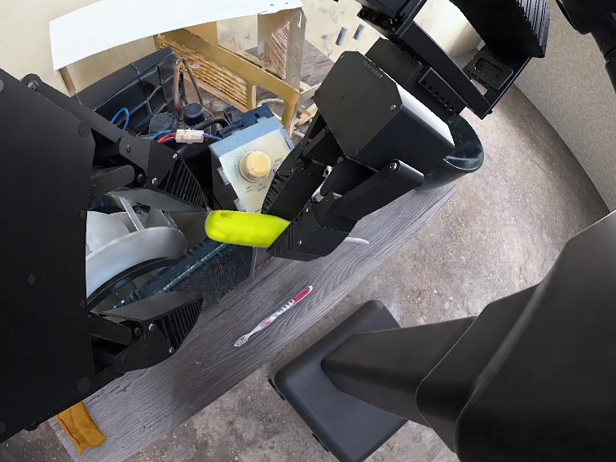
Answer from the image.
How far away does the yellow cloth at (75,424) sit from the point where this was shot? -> Somewhere near 32.6 cm.
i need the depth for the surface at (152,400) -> Around 40.5 cm.
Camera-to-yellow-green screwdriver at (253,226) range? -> I'd estimate 21.6 cm.
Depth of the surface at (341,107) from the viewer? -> That's 16.4 cm.
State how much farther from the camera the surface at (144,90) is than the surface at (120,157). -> 23.2 cm more distance.
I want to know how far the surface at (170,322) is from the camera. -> About 13.1 cm.
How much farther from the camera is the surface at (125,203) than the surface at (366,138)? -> Looks like 14.9 cm.
